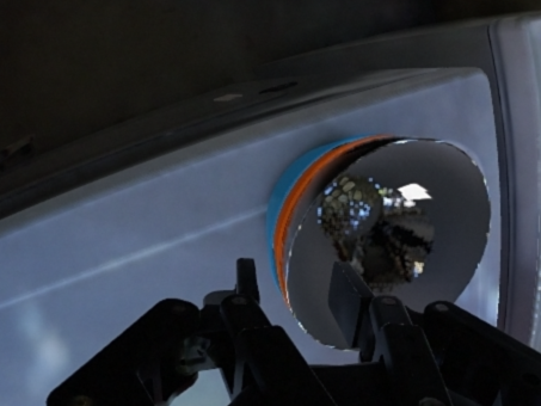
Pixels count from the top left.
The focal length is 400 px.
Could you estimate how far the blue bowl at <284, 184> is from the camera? 0.214 m
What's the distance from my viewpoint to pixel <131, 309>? 0.242 m
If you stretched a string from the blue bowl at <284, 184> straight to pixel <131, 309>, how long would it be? 0.129 m
